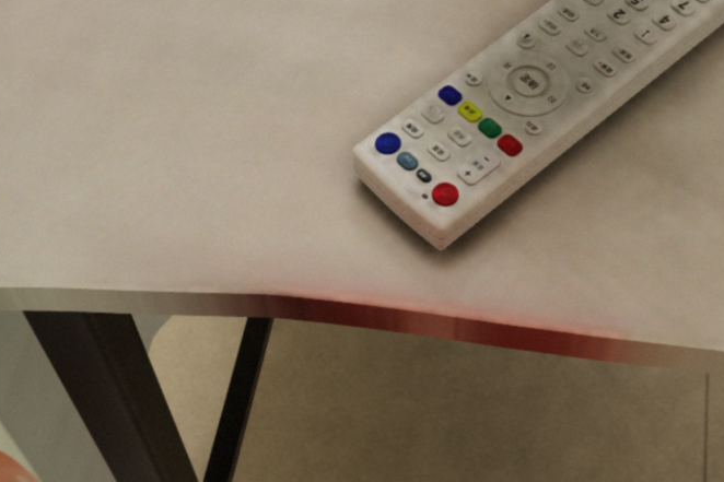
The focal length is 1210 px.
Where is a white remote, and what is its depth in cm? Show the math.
Position in the image: (526, 75)
Edge pixels: (519, 24), (599, 123)
Span in the image = sqrt((599 - 519)^2 + (123 - 24)^2) = 127 px
Real span ≈ 5.0 cm
Distance = focal length * real span / span in the image = 1210 * 5.0 / 127 = 47.6 cm
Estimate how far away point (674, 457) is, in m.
1.152
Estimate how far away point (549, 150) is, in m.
0.435
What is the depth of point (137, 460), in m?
0.731
